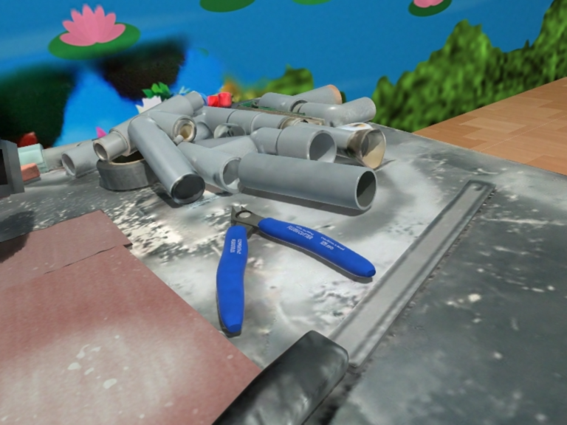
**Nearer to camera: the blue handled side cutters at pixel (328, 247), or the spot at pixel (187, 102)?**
the blue handled side cutters at pixel (328, 247)

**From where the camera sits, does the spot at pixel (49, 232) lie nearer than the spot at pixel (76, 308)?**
no

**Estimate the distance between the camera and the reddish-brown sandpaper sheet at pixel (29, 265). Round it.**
12 in

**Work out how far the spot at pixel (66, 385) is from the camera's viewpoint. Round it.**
8 in

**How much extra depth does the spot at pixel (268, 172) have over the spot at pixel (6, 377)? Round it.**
5 in

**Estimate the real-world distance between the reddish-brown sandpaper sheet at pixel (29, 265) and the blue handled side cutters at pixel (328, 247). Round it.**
7 in

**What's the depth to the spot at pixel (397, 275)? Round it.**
9 in

